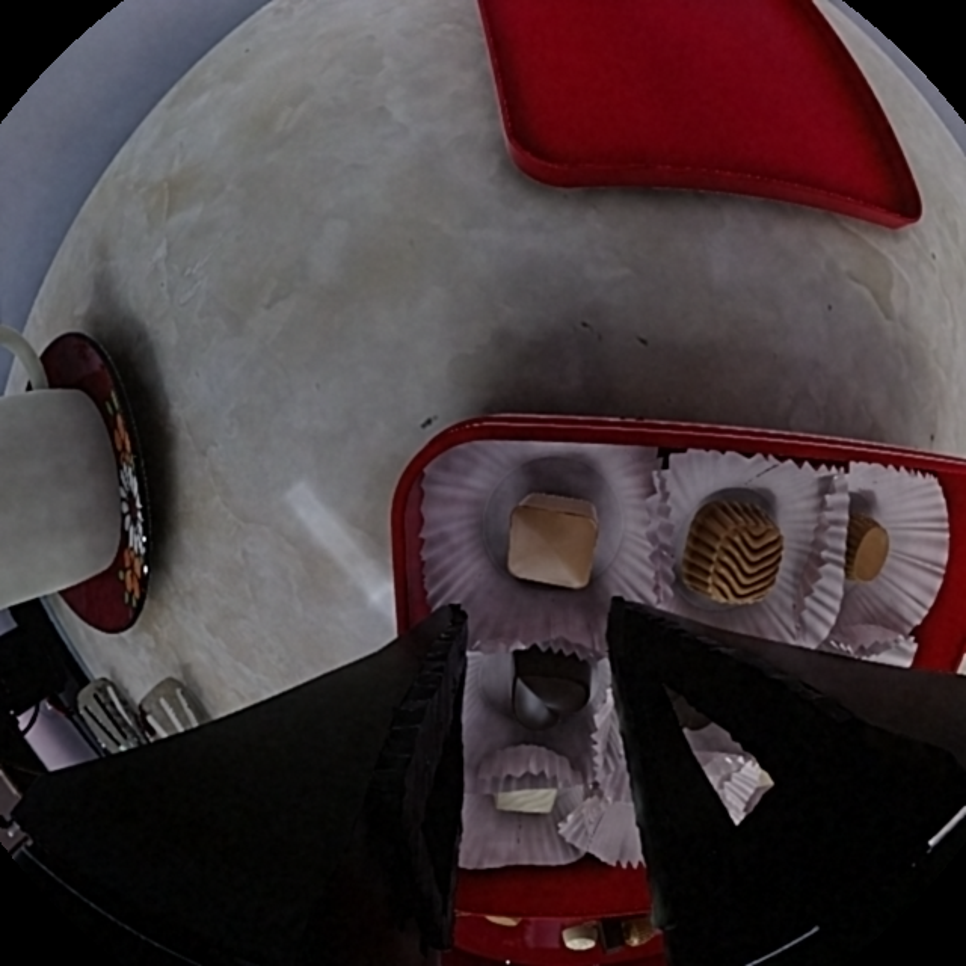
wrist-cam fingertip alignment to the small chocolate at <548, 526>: 0.2 inches to the right / 0.5 inches up
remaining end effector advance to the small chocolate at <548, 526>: 1.1 inches
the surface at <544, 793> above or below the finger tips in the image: below
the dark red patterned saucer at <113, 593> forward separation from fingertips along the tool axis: 2.2 inches
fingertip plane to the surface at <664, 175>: 1.8 inches
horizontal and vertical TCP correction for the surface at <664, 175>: 1.8 inches to the right / 4.7 inches up
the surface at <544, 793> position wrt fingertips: 0.5 inches to the right / 4.0 inches down / 0.8 inches forward
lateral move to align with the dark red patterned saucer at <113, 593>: 8.0 inches to the left
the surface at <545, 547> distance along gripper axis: 1.2 inches
